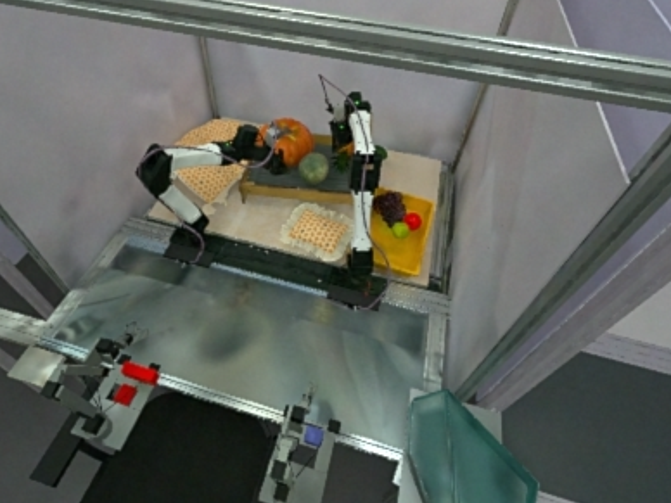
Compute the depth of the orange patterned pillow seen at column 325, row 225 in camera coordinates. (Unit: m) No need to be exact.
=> 1.5 m
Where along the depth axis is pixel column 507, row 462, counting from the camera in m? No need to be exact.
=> 1.1 m
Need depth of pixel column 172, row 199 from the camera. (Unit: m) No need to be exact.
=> 1.2 m
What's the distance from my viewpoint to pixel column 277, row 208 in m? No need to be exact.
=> 1.6 m
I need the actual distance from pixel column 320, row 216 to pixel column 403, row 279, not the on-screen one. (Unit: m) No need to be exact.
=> 0.4 m
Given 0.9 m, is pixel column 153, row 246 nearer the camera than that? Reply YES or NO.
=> NO
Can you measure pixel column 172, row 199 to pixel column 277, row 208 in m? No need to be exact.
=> 0.5 m
